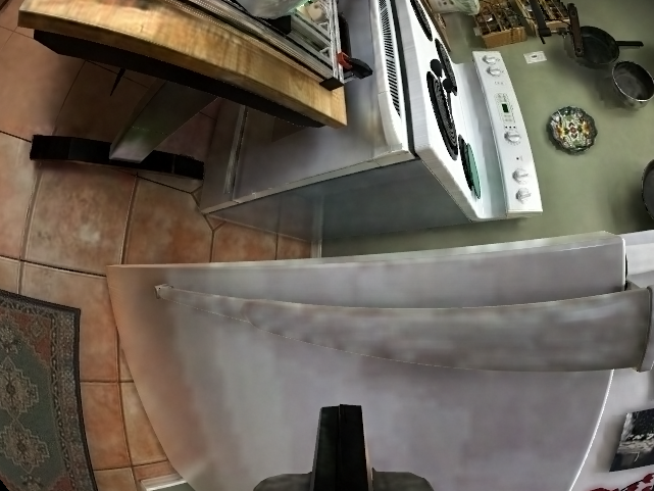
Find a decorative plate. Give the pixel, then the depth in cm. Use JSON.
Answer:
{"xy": [573, 126], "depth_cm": 79.2}

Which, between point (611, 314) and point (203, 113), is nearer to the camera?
point (611, 314)

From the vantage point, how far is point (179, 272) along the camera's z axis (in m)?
0.343

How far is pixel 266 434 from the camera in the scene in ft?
0.919

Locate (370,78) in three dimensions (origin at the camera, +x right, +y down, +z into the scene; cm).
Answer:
(10.2, -39.1, 59.2)

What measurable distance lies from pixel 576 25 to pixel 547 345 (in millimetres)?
966

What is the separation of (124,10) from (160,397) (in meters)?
0.737

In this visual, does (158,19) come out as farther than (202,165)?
No

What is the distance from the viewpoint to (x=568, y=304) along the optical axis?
8.2cm

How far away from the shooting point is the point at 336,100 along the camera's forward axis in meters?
0.552

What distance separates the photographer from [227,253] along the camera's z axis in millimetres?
1121

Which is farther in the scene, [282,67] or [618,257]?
[282,67]

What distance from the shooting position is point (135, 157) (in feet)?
2.184

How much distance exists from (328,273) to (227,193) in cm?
81.8

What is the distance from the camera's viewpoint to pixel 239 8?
12.01 inches

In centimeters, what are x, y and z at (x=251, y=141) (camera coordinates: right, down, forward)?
(-24.4, -33.0, 86.2)

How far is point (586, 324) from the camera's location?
0.249ft

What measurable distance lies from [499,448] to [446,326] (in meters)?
0.119
